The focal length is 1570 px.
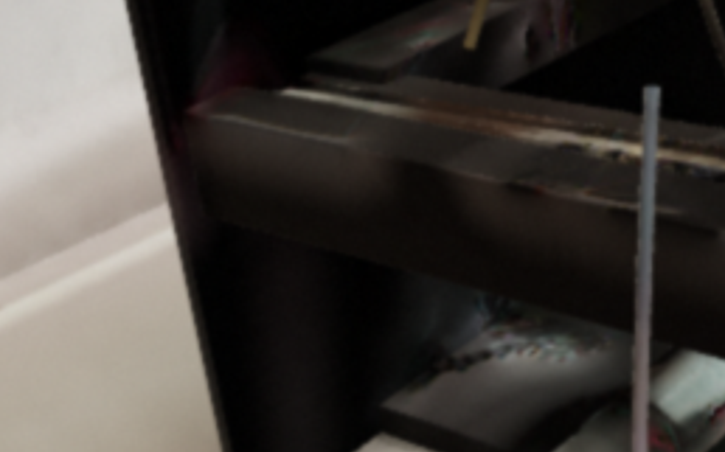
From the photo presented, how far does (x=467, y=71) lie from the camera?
413 millimetres

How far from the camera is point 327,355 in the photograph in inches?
17.37

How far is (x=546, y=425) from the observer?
1.439 ft

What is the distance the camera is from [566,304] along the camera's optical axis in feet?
1.053

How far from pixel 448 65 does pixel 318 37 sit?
0.035 m

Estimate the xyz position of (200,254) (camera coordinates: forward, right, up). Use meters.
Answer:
(0.398, -0.040, -0.007)

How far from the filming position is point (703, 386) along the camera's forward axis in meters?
0.382

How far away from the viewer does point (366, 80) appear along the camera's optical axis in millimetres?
395

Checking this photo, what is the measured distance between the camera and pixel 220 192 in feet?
1.271

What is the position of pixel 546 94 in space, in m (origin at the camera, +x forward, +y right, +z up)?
(0.492, 0.058, 0.041)

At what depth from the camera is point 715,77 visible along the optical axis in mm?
563

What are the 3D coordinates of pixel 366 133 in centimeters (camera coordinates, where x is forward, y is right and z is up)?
(35.5, 0.1, 2.1)

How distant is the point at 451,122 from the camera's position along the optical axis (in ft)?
1.158
